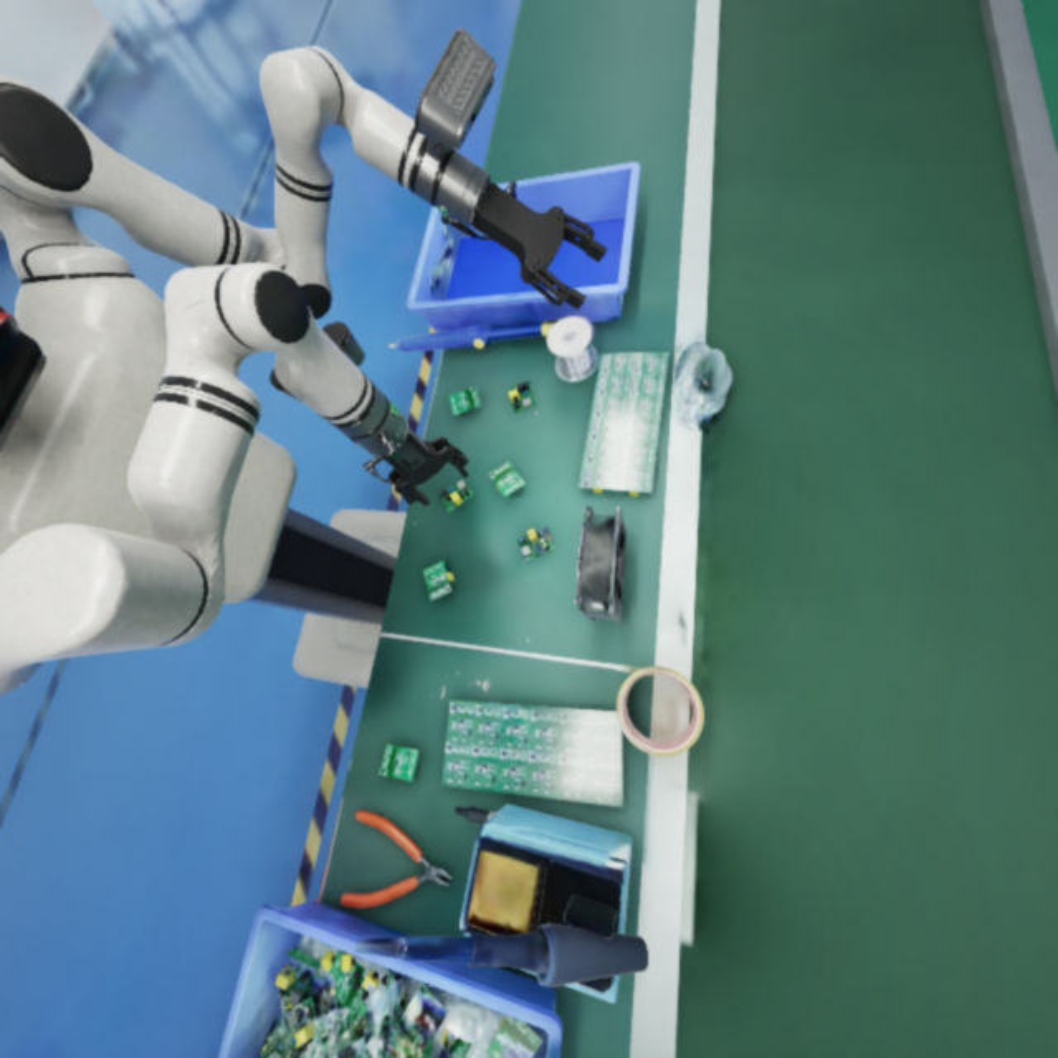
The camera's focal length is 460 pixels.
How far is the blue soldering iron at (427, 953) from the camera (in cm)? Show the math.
Real size ≈ 14.5 cm
Edge pixels: (357, 953), (548, 953)
Size in the image = 548 - 357 = 191 px
Distance = focal length × real size / size in the image = 460 × 14.5 / 191 = 34.9 cm
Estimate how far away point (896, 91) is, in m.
0.740
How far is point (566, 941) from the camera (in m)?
0.366
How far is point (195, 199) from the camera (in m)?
0.479
